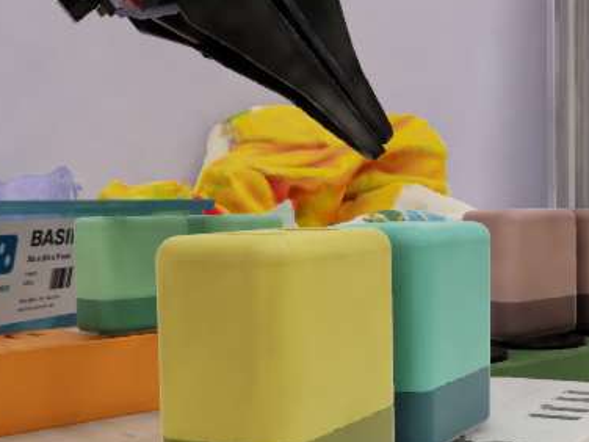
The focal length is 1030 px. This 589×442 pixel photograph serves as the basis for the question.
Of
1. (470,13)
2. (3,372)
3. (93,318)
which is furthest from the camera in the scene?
(470,13)

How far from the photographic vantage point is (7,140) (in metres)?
0.80

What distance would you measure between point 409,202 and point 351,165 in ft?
0.20

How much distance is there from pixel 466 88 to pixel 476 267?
826 mm

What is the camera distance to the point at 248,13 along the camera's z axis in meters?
0.32

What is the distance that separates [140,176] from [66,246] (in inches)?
13.37

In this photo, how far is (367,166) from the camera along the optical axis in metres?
0.86

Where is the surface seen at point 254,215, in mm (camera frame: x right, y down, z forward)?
(-17, -2, 451)

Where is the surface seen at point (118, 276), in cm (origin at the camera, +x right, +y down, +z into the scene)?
(-6.8, 2.2, 40.9)

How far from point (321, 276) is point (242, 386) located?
0.070 feet

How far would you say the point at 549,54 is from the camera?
1.07m

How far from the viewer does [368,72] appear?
965 mm

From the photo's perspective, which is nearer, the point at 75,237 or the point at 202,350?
the point at 202,350

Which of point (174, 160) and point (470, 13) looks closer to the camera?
point (174, 160)

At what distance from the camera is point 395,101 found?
980mm

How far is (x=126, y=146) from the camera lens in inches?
33.23

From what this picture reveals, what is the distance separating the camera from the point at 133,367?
1.351ft
